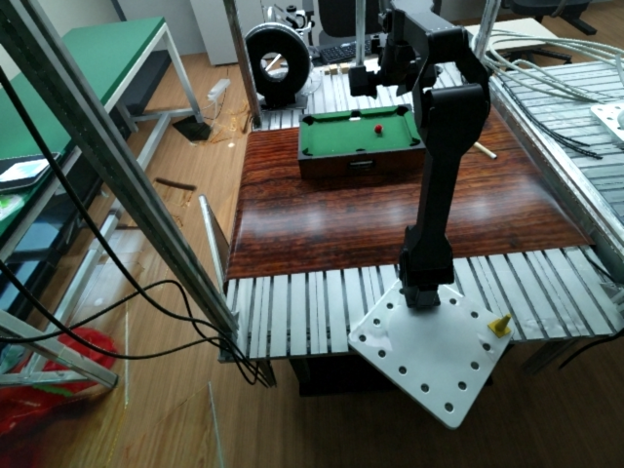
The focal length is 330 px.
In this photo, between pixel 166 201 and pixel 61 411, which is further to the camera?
pixel 166 201

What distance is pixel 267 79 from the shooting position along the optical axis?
3.848ft

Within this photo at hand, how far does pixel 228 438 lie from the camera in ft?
3.96

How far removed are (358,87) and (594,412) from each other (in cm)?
134.7

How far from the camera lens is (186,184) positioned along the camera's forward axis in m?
2.17

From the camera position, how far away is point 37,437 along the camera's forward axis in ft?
4.20

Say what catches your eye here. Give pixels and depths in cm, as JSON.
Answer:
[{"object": "yellow cone shaped marker", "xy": [494, 327], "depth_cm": 60.8}, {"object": "green mini pool table", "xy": [320, 152], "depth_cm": 91.8}]

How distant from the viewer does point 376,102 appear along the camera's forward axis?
118.5 centimetres

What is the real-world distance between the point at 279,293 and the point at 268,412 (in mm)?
759

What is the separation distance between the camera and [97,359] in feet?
4.68

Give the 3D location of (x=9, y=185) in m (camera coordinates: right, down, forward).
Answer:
(-0.973, -0.155, 1.062)

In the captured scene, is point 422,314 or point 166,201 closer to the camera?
point 422,314

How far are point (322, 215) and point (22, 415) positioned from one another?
1499mm

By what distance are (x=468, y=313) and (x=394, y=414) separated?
2.482 feet

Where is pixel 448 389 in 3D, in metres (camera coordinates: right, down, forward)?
(0.230, 0.261, 0.554)

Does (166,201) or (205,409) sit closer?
(205,409)

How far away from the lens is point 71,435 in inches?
50.00

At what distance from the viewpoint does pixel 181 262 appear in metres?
0.47
